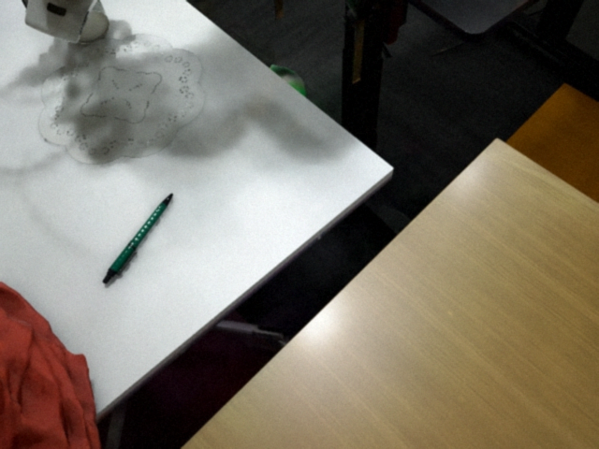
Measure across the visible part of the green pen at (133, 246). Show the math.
True span ≈ 14.0 cm
Opposite edges: (104, 284), (173, 196)
Span in pixels = √((173 − 104)² + (284 − 196)²) = 112 px
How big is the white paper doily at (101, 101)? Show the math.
True span ≈ 23.3 cm
Opposite edges: (43, 110), (201, 86)
Span in pixels = √((201 − 43)² + (110 − 86)²) = 160 px
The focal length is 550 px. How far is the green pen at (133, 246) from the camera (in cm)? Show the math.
Depth = focal length × true span ÷ span in pixels = 550 × 14.0 ÷ 112 = 68.8 cm
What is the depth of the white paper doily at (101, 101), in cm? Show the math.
Depth = focal length × true span ÷ span in pixels = 550 × 23.3 ÷ 160 = 80.1 cm
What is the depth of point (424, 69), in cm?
177.8
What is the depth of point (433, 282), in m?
0.65
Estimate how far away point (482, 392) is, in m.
0.59
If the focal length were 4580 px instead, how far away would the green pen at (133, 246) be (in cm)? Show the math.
Depth = focal length × true span ÷ span in pixels = 4580 × 14.0 ÷ 112 = 572.5 cm
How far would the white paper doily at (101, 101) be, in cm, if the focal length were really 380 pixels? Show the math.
Depth = focal length × true span ÷ span in pixels = 380 × 23.3 ÷ 160 = 55.3 cm
